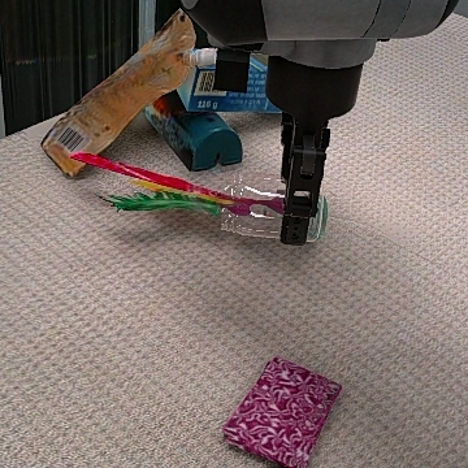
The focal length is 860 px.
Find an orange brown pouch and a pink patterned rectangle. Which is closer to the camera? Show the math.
Orange brown pouch: at (102, 112), depth: about 83.5 cm
Pink patterned rectangle: at (302, 402), depth: about 61.9 cm
Depths: 61.9 < 83.5
Answer: pink patterned rectangle
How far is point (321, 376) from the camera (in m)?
0.641
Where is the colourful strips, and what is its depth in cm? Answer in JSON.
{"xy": [208, 200], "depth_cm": 76.4}
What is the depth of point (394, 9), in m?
0.512
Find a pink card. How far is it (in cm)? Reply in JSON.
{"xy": [307, 451], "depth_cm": 58.7}
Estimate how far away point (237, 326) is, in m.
0.686
